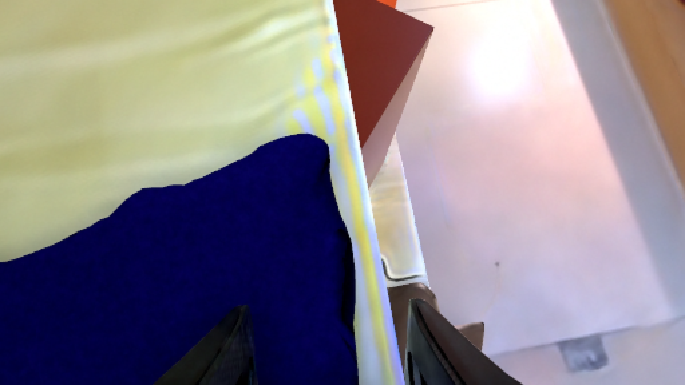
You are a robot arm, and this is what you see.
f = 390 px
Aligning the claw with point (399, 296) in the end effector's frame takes 3in to the right and 9in down.
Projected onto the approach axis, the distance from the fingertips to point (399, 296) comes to 11in.
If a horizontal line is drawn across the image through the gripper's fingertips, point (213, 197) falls above it.
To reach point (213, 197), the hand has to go left.
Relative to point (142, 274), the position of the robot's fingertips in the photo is lower.
